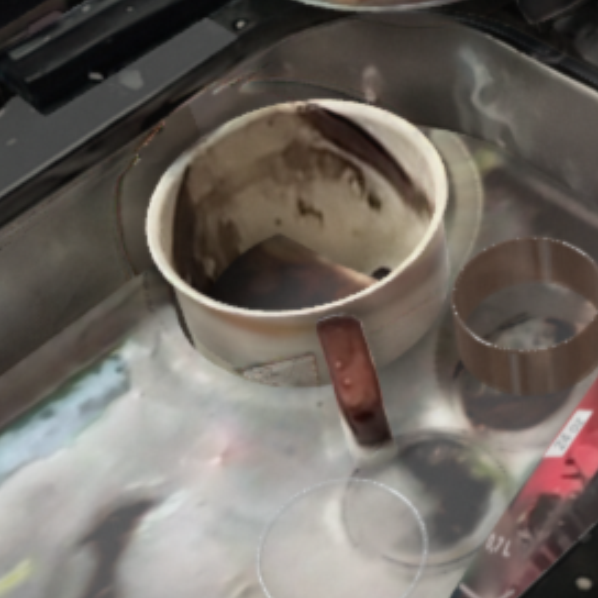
1. I'm wondering whether the cream saucepan is less wide than 0.11 m. (yes/no)
no
2. How far does the camera sit from the brown glass seen at [579, 264] (m)? A rough figure will do. Leave out the unit.
0.82
3. What's the distance to the cream saucepan from the camera position (m)? A rough figure will do. Leave out the unit.
0.89
